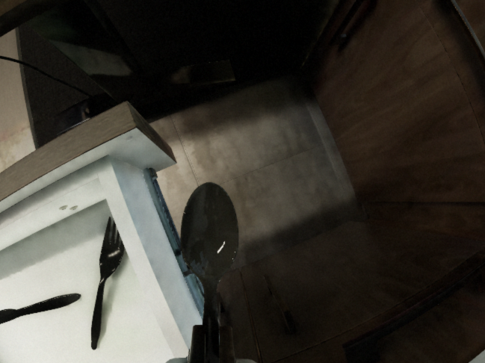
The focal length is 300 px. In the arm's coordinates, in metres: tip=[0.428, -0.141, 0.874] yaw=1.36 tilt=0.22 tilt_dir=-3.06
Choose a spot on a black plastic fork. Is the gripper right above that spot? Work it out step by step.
Black plastic fork: at (116, 255)
Spot straight below the gripper: (221, 226)
Gap right in the picture ≈ -0.095 m
Gap up in the picture ≈ 0.028 m (measured in the arm's xy plane; from this camera angle, the point appears below the landing spot)
Picture right, in the arm's axes = (cos(yaw), sin(yaw)) = (cos(1.36), sin(1.36)) = (0.209, 0.978)
Picture up, in the arm's axes = (-sin(yaw), cos(yaw)) = (-0.978, 0.209)
Move = gap right * picture right + gap up * picture up = -0.095 * (0.209, 0.978) + 0.028 * (-0.978, 0.209) = (-0.047, -0.087) m
New position = tip + move = (0.428, -0.141) + (-0.047, -0.087) = (0.381, -0.228) m
Distance to move = sqrt((-0.047)^2 + (-0.087)^2) = 0.099 m
Lined up (within 0.02 m)? 0.099 >= 0.02, so no
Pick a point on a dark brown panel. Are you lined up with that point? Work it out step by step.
Dark brown panel: at (312, 295)
Spot straight below the gripper: (221, 226)
Gap right in the picture ≈ 0.160 m
Gap up in the picture ≈ -0.077 m
Picture right, in the arm's axes = (cos(yaw), sin(yaw)) = (cos(1.36), sin(1.36)) = (0.209, 0.978)
Picture up, in the arm's axes = (-sin(yaw), cos(yaw)) = (-0.978, 0.209)
Move = gap right * picture right + gap up * picture up = 0.160 * (0.209, 0.978) + (-0.077) * (-0.978, 0.209) = (0.109, 0.140) m
New position = tip + move = (0.428, -0.141) + (0.109, 0.140) = (0.537, -0.001) m
Distance to move = sqrt(0.109^2 + 0.140^2) = 0.177 m
Lined up (within 0.02 m)? 0.177 >= 0.02, so no
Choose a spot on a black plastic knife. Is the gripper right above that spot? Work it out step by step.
Black plastic knife: at (41, 305)
Spot straight below the gripper: (221, 226)
Gap right in the picture ≈ -0.190 m
Gap up in the picture ≈ -0.034 m
Picture right, in the arm's axes = (cos(yaw), sin(yaw)) = (cos(1.36), sin(1.36)) = (0.209, 0.978)
Picture up, in the arm's axes = (-sin(yaw), cos(yaw)) = (-0.978, 0.209)
Move = gap right * picture right + gap up * picture up = -0.190 * (0.209, 0.978) + (-0.034) * (-0.978, 0.209) = (-0.006, -0.193) m
New position = tip + move = (0.428, -0.141) + (-0.006, -0.193) = (0.422, -0.334) m
Distance to move = sqrt((-0.006)^2 + (-0.193)^2) = 0.193 m
Lined up (within 0.02 m)? 0.193 >= 0.02, so no
